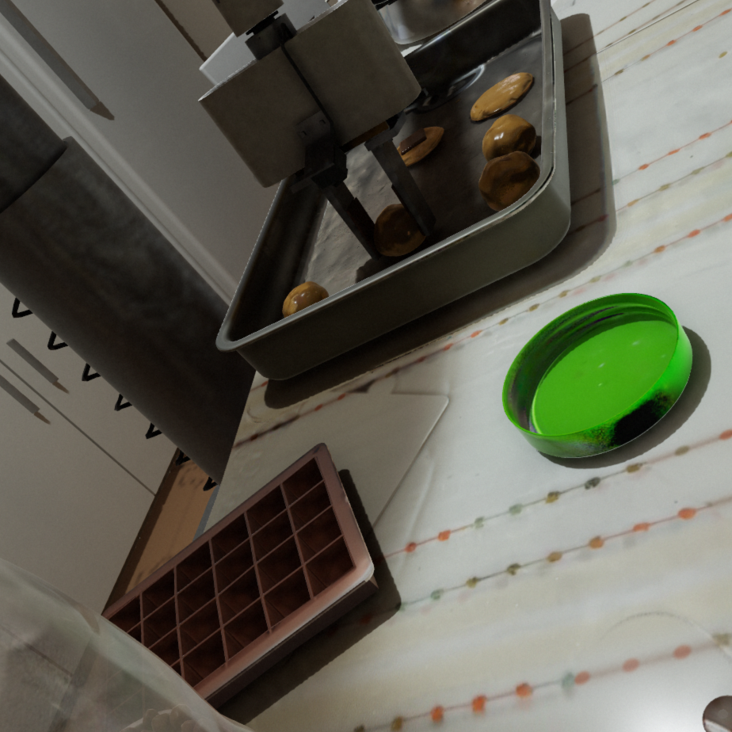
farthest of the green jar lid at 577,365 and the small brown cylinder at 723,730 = the green jar lid
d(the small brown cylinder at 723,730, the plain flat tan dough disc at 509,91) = 63.0 centimetres
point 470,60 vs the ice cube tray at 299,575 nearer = the ice cube tray at 299,575
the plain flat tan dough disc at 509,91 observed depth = 82.0 centimetres
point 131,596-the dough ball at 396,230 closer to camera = point 131,596
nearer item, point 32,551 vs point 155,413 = point 155,413
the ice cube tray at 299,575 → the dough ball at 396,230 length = 31.3 centimetres
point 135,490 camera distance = 227.1 centimetres
